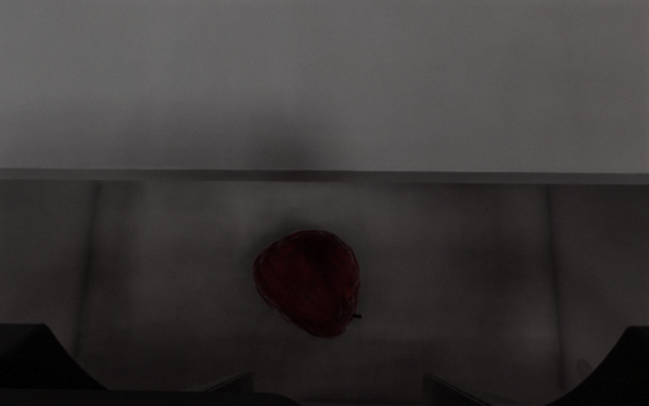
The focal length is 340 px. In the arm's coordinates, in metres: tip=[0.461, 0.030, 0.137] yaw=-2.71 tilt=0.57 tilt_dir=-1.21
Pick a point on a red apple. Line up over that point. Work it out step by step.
Red apple: at (310, 264)
Where the gripper would land: (332, 328)
Error right in the image ≈ -0.014 m
Error up in the image ≈ 0.048 m
Image right, in the arm's axes = (cos(yaw), sin(yaw)) = (cos(-2.71), sin(-2.71)) = (-0.908, -0.418)
Image up, in the arm's axes = (-sin(yaw), cos(yaw)) = (0.418, -0.908)
Move = error right * image right + error up * image up = -0.014 * (-0.908, -0.418) + 0.048 * (0.418, -0.908) = (0.033, -0.038) m
Goal = tip + move = (0.461, 0.030) + (0.033, -0.038) = (0.494, -0.008) m
Length of the move = sqrt(0.033^2 + (-0.038)^2) = 0.050 m
Lined up before moving (within 0.02 m)? 0.050 >= 0.02, so no
